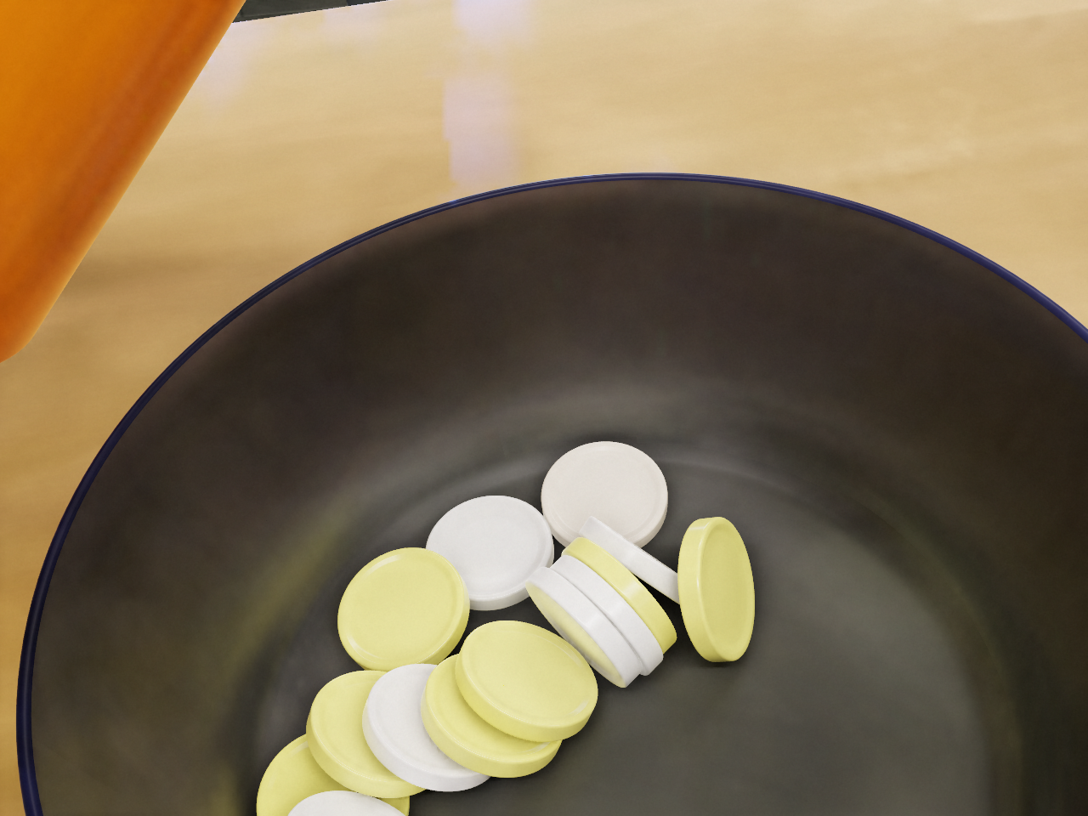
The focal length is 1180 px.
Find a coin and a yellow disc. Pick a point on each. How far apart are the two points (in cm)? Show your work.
Coin: at (582, 637), depth ~ 21.5 cm
Yellow disc: at (728, 598), depth ~ 22.0 cm
Offset in the image plane ~ 2.8 cm
Depth offset = 22.0 - 21.5 = 0.5 cm
Straight-line distance = sqrt(offset in the image plane**2 + depth offset**2) = sqrt(2.8**2 + 0.5**2) = 2.8 cm
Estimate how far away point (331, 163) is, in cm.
35.7
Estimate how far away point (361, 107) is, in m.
0.38
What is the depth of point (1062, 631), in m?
0.19
